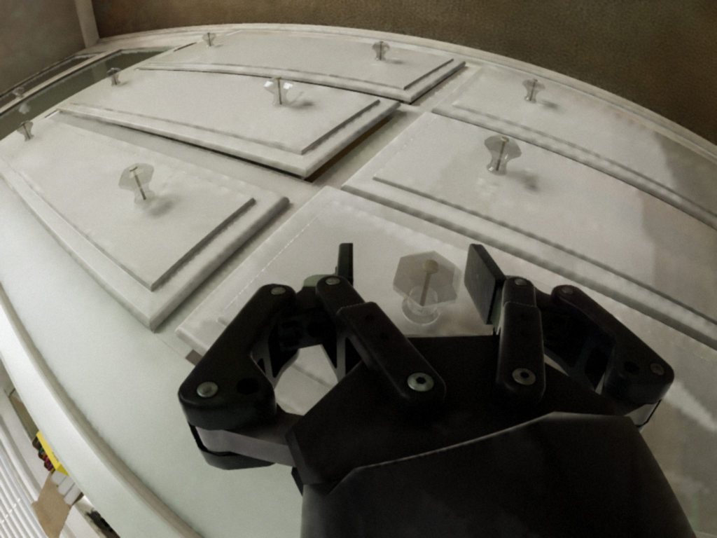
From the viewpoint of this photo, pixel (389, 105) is 40 cm away.
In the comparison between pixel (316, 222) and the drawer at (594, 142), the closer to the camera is pixel (316, 222).
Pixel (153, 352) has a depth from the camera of 19 cm.
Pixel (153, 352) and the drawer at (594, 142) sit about 51 cm from each other.
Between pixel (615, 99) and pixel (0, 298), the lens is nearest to pixel (0, 298).
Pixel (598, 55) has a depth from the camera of 52 cm.
